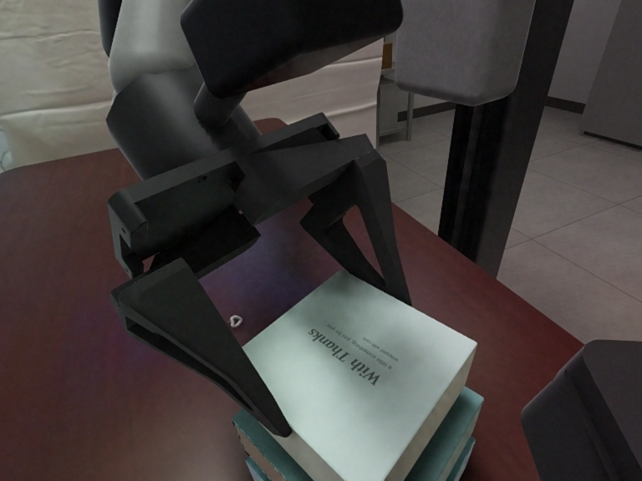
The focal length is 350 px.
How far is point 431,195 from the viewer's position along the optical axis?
199.5 centimetres

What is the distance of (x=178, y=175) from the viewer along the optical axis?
0.121 metres

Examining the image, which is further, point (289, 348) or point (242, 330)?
point (242, 330)

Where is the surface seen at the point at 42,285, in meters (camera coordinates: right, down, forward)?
(-0.317, 0.051, 0.399)

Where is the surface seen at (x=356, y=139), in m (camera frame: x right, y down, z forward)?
(0.017, -0.049, 0.168)

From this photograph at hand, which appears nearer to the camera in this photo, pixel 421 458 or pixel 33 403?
pixel 421 458

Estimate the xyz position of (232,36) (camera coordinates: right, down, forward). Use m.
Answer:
(-0.020, -0.046, 0.079)

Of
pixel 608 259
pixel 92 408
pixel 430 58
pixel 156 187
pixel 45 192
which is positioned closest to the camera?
pixel 156 187

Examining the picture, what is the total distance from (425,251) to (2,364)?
0.420 m

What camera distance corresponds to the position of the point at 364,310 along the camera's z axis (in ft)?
0.573

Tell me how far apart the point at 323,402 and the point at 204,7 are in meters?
0.133

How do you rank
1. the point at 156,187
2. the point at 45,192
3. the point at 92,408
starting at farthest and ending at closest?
1. the point at 45,192
2. the point at 92,408
3. the point at 156,187

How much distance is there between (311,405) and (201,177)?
0.316 feet

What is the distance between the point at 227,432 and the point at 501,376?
20.6 centimetres

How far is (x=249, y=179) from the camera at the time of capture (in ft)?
0.436

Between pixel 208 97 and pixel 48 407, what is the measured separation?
290mm

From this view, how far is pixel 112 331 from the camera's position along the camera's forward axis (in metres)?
0.333

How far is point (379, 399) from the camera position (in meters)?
0.137

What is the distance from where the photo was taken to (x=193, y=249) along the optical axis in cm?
16.1

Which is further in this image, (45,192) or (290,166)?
(45,192)

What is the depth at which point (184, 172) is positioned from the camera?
123 millimetres

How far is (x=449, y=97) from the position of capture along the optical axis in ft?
1.589

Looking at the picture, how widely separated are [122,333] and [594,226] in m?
1.970
